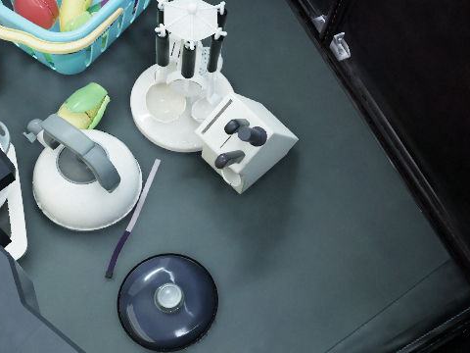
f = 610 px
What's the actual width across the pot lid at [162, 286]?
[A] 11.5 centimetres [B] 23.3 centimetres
[A] 11.5 centimetres
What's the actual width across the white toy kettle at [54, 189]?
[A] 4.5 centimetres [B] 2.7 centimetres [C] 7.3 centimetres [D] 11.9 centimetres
[D] 11.9 centimetres
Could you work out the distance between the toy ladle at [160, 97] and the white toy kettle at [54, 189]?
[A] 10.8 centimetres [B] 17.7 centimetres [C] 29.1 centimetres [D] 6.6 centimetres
[B] 17.7 centimetres
